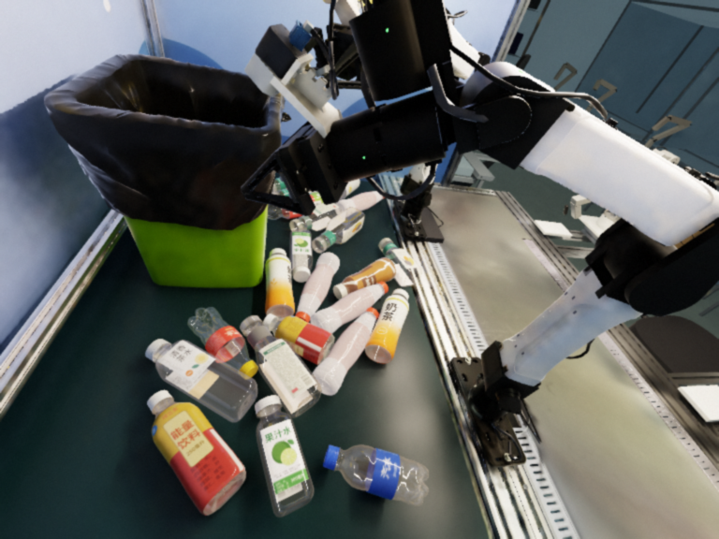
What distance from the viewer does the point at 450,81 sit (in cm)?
24.5

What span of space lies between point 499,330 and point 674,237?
20.30 inches

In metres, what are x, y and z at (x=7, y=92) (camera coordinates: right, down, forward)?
(-0.502, -0.253, 0.446)

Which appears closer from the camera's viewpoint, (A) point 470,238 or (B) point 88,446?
(B) point 88,446

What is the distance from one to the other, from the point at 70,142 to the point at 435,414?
0.70 meters

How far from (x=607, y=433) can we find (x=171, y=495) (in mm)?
778

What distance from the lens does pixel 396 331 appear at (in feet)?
2.11

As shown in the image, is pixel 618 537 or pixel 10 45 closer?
pixel 10 45

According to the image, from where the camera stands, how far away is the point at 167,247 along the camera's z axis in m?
0.59

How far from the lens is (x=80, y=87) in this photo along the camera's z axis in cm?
44.1

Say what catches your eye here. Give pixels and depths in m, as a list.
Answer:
- yellow red plastic bottle [208, 452]: 0.415 m
- pale pink plastic bottle [317, 284]: 0.686 m
- clear plastic bottle [388, 466]: 0.452 m
- bin [121, 112]: 0.411 m

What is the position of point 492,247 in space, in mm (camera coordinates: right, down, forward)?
(442, -73, 1039)

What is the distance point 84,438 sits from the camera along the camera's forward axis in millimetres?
452

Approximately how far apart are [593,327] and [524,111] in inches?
11.76

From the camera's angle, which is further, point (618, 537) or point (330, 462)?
point (618, 537)

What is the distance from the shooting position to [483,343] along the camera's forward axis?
0.73 m

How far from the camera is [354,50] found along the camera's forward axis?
440mm

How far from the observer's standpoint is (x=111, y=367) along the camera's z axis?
529 mm
